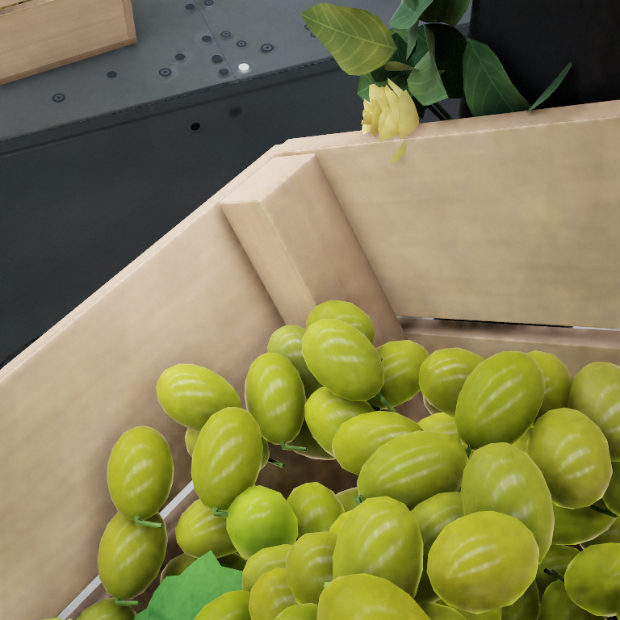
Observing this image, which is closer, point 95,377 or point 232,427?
point 232,427

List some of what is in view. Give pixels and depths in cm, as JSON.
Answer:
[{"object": "rose garland", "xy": [443, 63], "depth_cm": 29.7}]

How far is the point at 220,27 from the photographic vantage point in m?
1.01

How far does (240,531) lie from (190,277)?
0.277 feet

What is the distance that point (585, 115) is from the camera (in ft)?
0.82

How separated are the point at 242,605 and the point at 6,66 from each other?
79.8cm

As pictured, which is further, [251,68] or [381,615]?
[251,68]

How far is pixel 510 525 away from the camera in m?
0.19

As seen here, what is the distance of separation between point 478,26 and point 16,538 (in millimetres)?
179

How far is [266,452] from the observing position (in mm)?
306

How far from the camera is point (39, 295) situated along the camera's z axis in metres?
1.08

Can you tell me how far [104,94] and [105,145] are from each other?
0.05 m

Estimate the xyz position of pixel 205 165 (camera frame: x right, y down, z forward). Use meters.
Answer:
(-0.101, -0.140, 1.033)

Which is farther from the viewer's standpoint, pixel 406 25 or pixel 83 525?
pixel 83 525

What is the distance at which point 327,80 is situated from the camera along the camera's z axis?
1.01 metres

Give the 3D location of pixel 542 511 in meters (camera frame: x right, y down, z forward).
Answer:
(0.044, 0.039, 0.205)

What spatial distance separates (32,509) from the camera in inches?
11.15

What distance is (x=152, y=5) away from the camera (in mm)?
1026
